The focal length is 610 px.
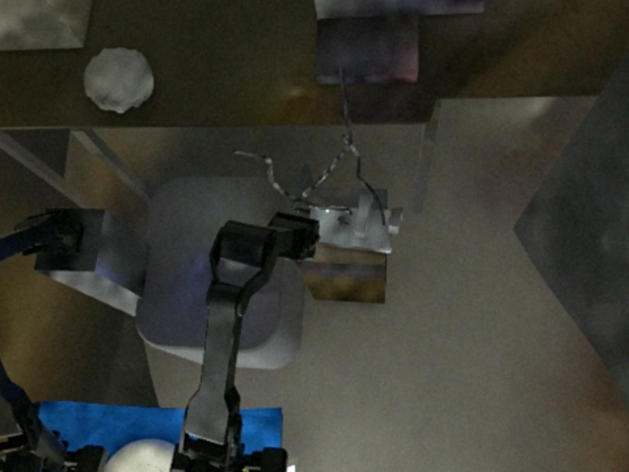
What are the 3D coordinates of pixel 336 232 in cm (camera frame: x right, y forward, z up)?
(5.2, 148.0, 0.8)

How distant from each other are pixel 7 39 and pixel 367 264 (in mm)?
1043

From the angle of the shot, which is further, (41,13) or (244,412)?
(41,13)

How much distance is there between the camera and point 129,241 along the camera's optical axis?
4.637ft

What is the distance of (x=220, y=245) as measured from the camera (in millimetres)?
832

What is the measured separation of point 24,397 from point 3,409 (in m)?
0.041

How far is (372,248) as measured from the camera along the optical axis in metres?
1.463

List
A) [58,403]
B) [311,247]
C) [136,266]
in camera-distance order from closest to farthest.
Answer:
[311,247] < [58,403] < [136,266]

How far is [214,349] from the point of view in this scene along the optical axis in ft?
2.635

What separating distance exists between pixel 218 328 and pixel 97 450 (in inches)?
17.00

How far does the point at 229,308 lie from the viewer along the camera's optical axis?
0.781 metres

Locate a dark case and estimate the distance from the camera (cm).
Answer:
[351,38], 135.7 cm

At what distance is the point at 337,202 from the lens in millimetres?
1531

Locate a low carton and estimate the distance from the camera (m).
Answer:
[351, 270], 1.540 m

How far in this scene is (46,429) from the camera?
980mm

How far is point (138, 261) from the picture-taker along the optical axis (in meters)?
1.470

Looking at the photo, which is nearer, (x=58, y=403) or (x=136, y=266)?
(x=58, y=403)

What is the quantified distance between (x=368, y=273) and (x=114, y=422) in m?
0.712

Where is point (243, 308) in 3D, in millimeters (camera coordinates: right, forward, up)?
(-93, 792, -95)
